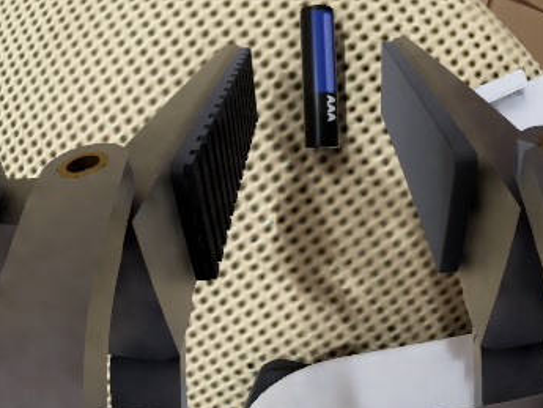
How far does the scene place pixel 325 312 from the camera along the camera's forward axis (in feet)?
0.465

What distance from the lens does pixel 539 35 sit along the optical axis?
0.863 meters

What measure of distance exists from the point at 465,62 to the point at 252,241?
91 millimetres

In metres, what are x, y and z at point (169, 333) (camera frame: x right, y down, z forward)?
(-0.013, 0.016, 0.053)

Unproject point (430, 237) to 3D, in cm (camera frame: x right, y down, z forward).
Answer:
(2.5, 0.6, 6.6)

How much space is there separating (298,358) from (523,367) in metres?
0.105

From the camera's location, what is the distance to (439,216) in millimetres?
60

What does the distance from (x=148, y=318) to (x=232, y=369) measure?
0.106m

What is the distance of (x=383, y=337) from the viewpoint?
0.141m

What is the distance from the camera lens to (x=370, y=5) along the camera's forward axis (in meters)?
0.129

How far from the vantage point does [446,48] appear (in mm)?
129

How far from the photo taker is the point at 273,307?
5.63 inches

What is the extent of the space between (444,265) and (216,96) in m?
0.047

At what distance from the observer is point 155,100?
138 millimetres
